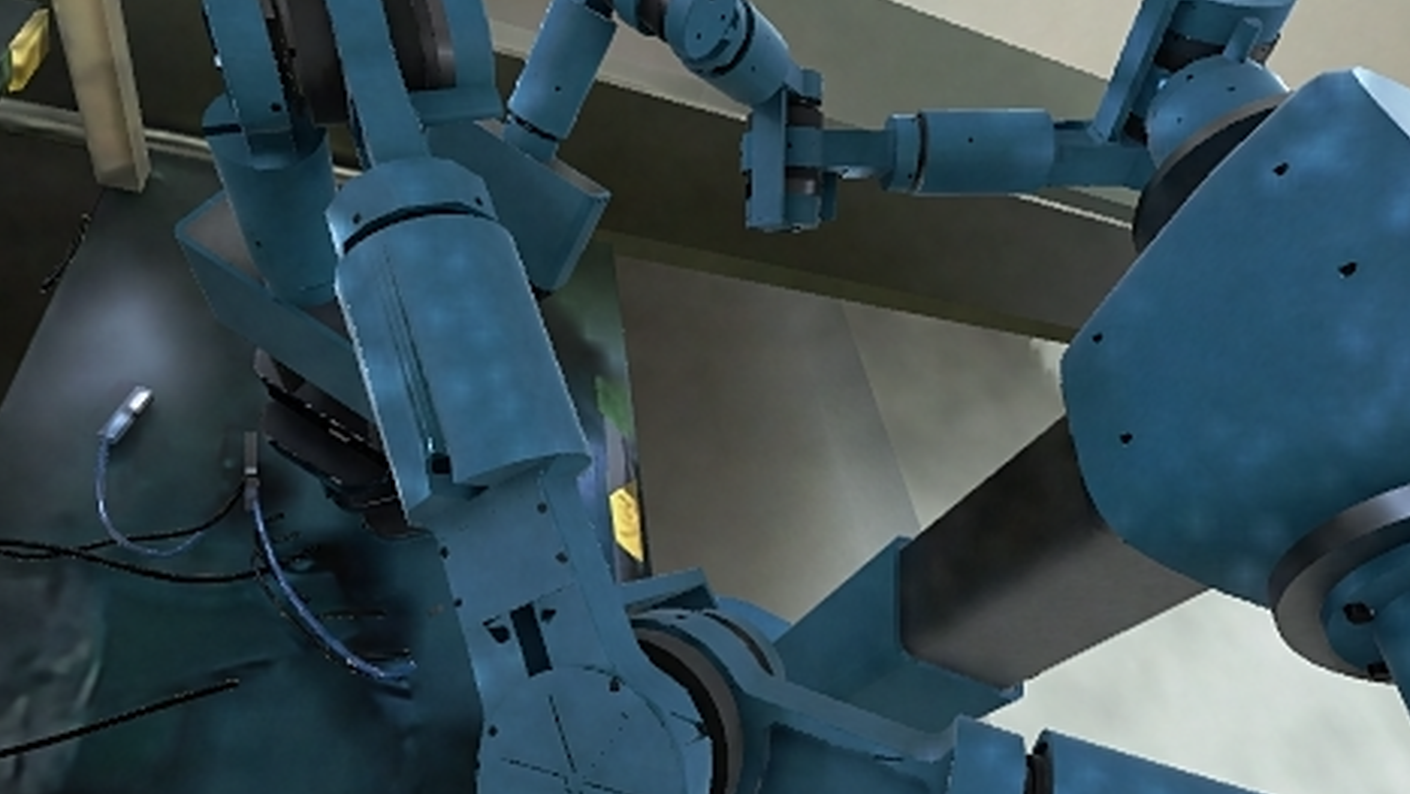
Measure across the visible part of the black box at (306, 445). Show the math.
Real size ≈ 10.8 cm
Edge pixels: (260, 416), (375, 489)
Apparent size = √((375 - 260)² + (489 - 416)²) = 136 px
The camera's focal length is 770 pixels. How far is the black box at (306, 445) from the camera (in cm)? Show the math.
Depth = focal length · real size / apparent size = 770 · 10.8 / 136 = 61.1 cm
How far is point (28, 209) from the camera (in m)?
1.647
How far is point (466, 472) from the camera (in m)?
0.240
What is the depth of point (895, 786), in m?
0.267
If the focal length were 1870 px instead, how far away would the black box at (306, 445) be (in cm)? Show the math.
Depth = focal length · real size / apparent size = 1870 · 10.8 / 136 = 148.5 cm
